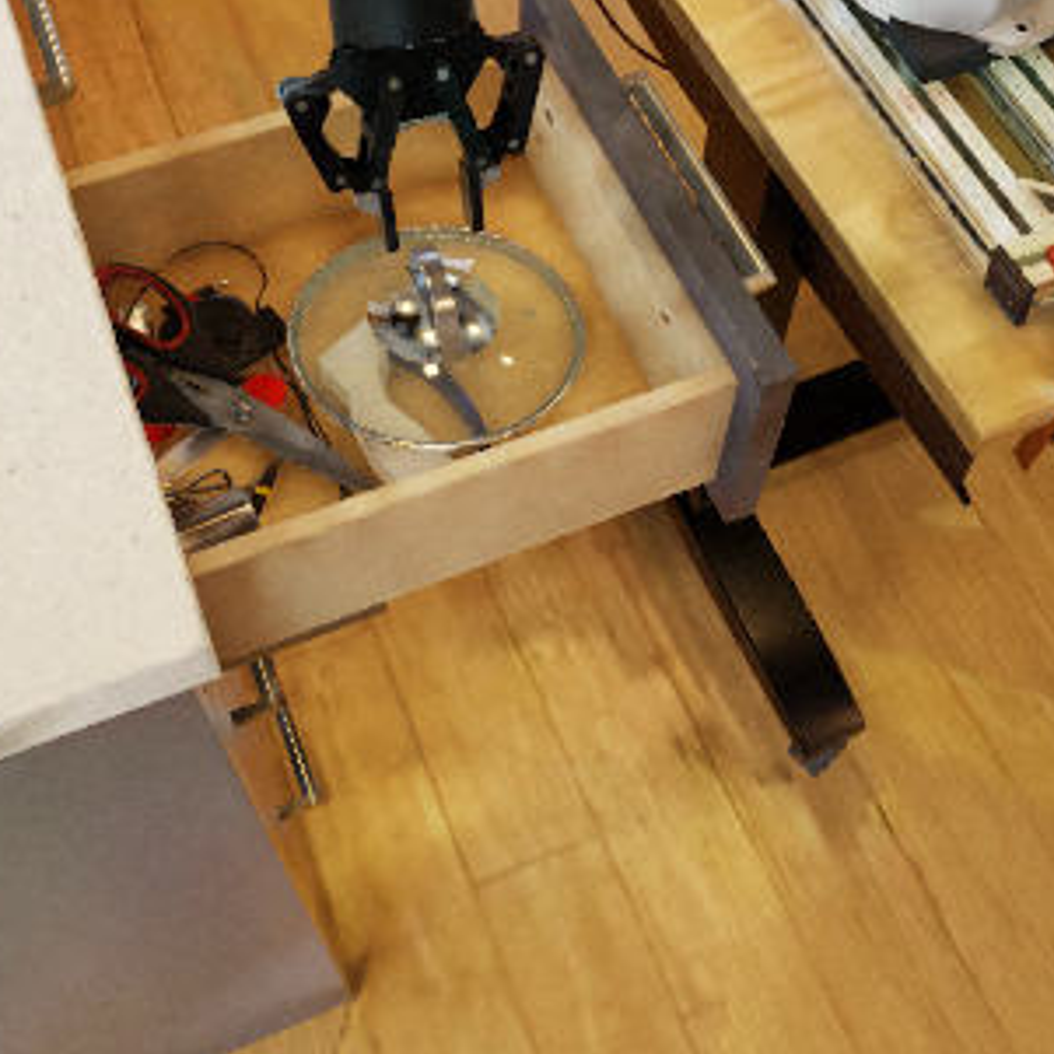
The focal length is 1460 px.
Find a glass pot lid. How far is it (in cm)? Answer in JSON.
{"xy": [488, 334], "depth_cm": 83.0}
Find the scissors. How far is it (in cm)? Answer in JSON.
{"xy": [278, 432], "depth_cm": 81.6}
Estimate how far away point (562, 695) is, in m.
1.543
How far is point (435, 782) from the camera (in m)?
1.493
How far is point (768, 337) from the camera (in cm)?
73.0
